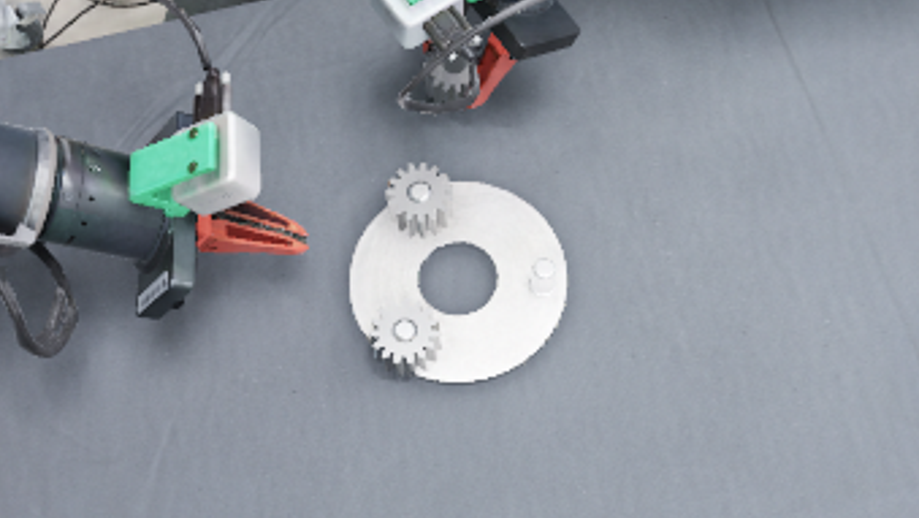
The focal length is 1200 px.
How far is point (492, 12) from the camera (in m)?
0.70
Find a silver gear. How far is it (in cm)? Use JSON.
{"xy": [380, 343], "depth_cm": 71.5}
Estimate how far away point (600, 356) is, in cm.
74.0
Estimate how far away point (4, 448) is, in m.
0.74
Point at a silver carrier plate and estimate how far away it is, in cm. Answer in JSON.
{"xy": [486, 337], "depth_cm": 74.0}
